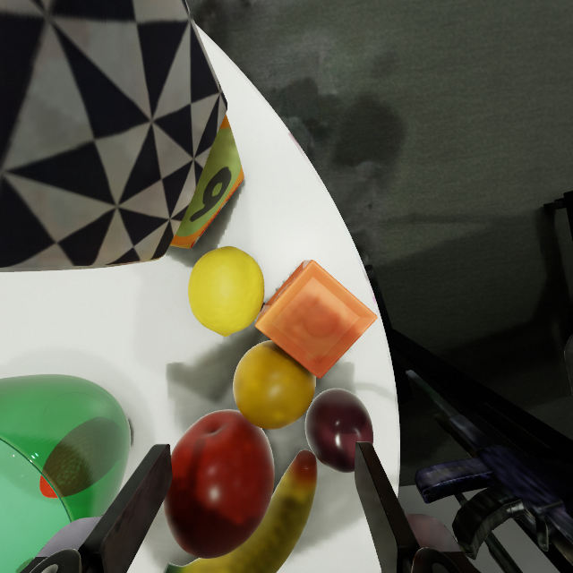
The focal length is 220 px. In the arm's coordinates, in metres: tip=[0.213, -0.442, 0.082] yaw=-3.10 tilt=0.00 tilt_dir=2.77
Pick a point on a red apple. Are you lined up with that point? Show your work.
Red apple: pixel (228, 484)
Spot straight below the gripper: (269, 409)
Error right in the image: about -0.024 m
Error up in the image: about -0.041 m
Image right, in the arm's axes = (cos(yaw), sin(yaw)) = (cos(-3.10), sin(-3.10)) = (-0.999, -0.042)
Image up, in the arm's axes = (-sin(yaw), cos(yaw)) = (0.042, -0.999)
Move = error right * image right + error up * image up = -0.024 * (-0.999, -0.042) + (-0.041) * (0.042, -0.999) = (0.022, 0.042) m
Goal = tip + move = (0.213, -0.442) + (0.022, 0.042) = (0.235, -0.400) m
Distance to move = sqrt(0.022^2 + 0.042^2) = 0.047 m
Lined up (within 0.02 m)? 0.047 >= 0.02, so no
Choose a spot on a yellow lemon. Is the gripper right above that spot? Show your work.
Yellow lemon: pixel (241, 283)
Spot straight below the gripper: (269, 409)
Error right in the image: about -0.017 m
Error up in the image: about 0.079 m
Image right, in the arm's axes = (cos(yaw), sin(yaw)) = (cos(-3.10), sin(-3.10)) = (-0.999, -0.042)
Image up, in the arm's axes = (-sin(yaw), cos(yaw)) = (0.042, -0.999)
Move = error right * image right + error up * image up = -0.017 * (-0.999, -0.042) + 0.079 * (0.042, -0.999) = (0.020, -0.078) m
Goal = tip + move = (0.213, -0.442) + (0.020, -0.078) = (0.233, -0.520) m
Distance to move = sqrt(0.020^2 + (-0.078)^2) = 0.081 m
Lined up (within 0.02 m)? 0.081 >= 0.02, so no
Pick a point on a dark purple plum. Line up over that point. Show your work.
Dark purple plum: pixel (346, 420)
Spot straight below the gripper: (269, 409)
Error right in the image: about 0.053 m
Error up in the image: about -0.018 m
Image right, in the arm's axes = (cos(yaw), sin(yaw)) = (cos(-3.10), sin(-3.10)) = (-0.999, -0.042)
Image up, in the arm's axes = (-sin(yaw), cos(yaw)) = (0.042, -0.999)
Move = error right * image right + error up * image up = 0.053 * (-0.999, -0.042) + (-0.018) * (0.042, -0.999) = (-0.054, 0.016) m
Goal = tip + move = (0.213, -0.442) + (-0.054, 0.016) = (0.159, -0.426) m
Distance to move = sqrt((-0.054)^2 + 0.016^2) = 0.056 m
Lined up already (within 0.02 m)? 0.056 >= 0.02, so no
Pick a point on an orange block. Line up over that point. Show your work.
Orange block: pixel (293, 315)
Spot straight below the gripper: (269, 409)
Error right in the image: about 0.014 m
Error up in the image: about 0.059 m
Image right, in the arm's axes = (cos(yaw), sin(yaw)) = (cos(-3.10), sin(-3.10)) = (-0.999, -0.042)
Image up, in the arm's axes = (-sin(yaw), cos(yaw)) = (0.042, -0.999)
Move = error right * image right + error up * image up = 0.014 * (-0.999, -0.042) + 0.059 * (0.042, -0.999) = (-0.012, -0.060) m
Goal = tip + move = (0.213, -0.442) + (-0.012, -0.060) = (0.201, -0.502) m
Distance to move = sqrt((-0.012)^2 + (-0.060)^2) = 0.061 m
Lined up already (within 0.02 m)? 0.061 >= 0.02, so no
